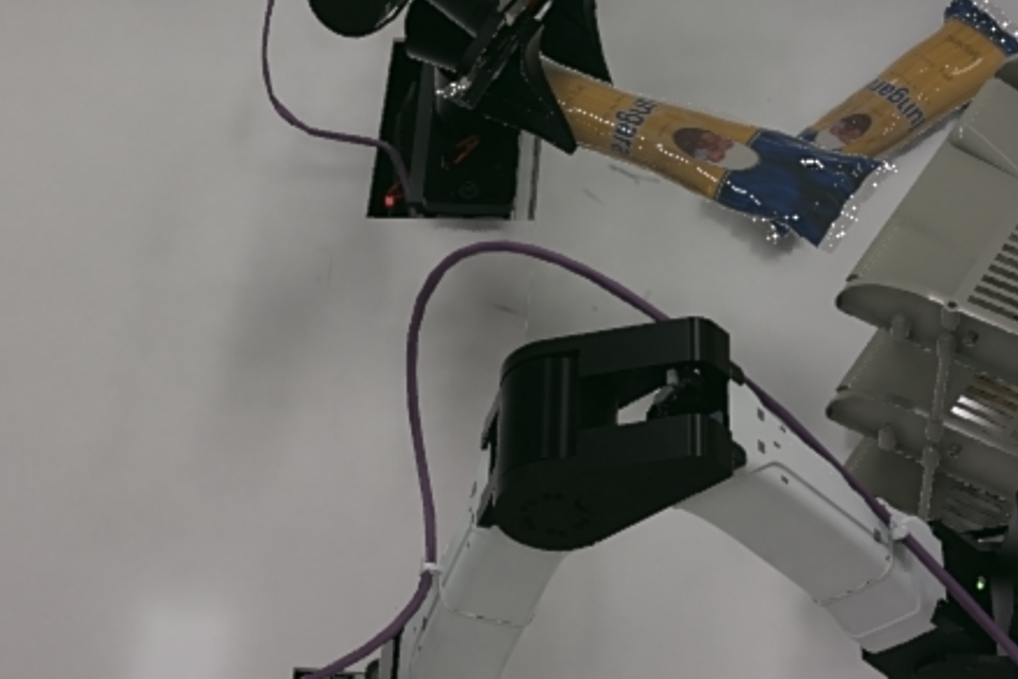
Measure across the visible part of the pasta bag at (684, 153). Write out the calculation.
Physical size: about 21.0 cm
Edge pixels: (564, 117), (859, 207)
Apparent size = sqrt((859 - 564)^2 + (207 - 117)^2) = 308 px
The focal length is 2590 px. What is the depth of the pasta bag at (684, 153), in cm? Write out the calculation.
Depth = focal length * physical size / apparent size = 2590 * 21.0 / 308 = 176.6 cm
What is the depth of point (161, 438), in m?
1.847
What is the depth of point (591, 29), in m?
1.799
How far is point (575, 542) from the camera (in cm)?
132.6
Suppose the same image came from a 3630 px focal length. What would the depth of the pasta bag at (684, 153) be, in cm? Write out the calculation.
Depth = focal length * physical size / apparent size = 3630 * 21.0 / 308 = 247.5 cm
